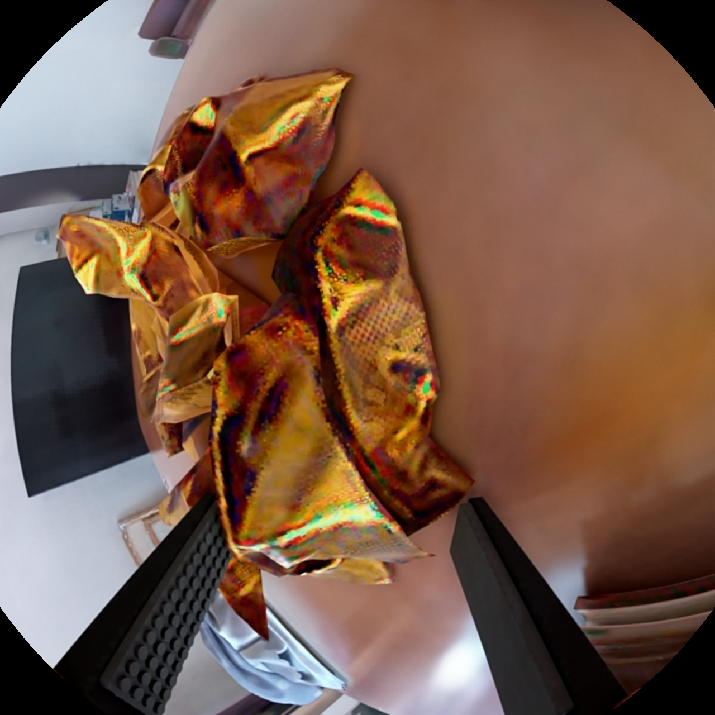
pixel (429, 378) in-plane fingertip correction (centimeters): right 2.5, then up 4.2
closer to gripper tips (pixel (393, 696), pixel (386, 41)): pixel (386, 41)
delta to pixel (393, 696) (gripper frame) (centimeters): right 4.4, then down 33.5, then forward 3.7
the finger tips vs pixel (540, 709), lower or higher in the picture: higher
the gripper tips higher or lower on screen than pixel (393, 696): higher
